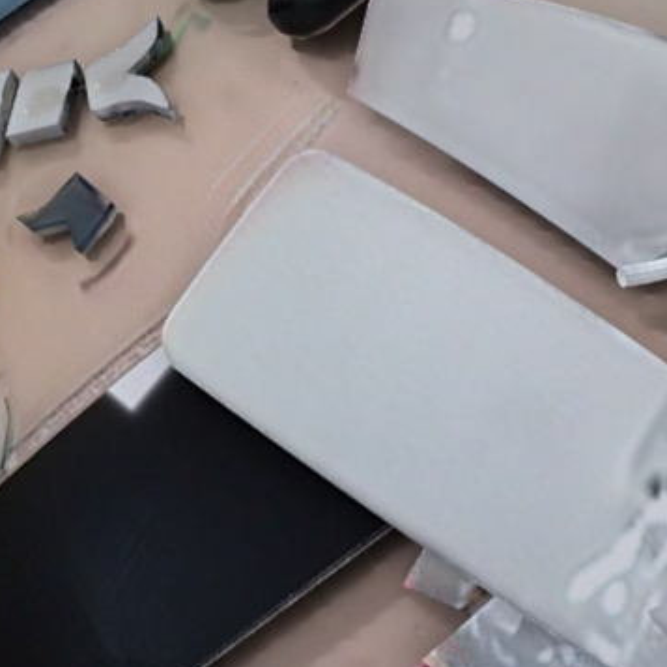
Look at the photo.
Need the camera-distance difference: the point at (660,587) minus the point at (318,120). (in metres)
-0.069 meters
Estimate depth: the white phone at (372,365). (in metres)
0.141 meters
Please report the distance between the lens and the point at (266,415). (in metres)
0.142 meters
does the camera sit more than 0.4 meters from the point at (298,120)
no
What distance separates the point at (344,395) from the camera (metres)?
0.141 meters
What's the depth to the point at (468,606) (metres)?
0.138 meters
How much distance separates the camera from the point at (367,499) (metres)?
0.134 meters
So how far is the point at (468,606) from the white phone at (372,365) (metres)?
0.058 meters
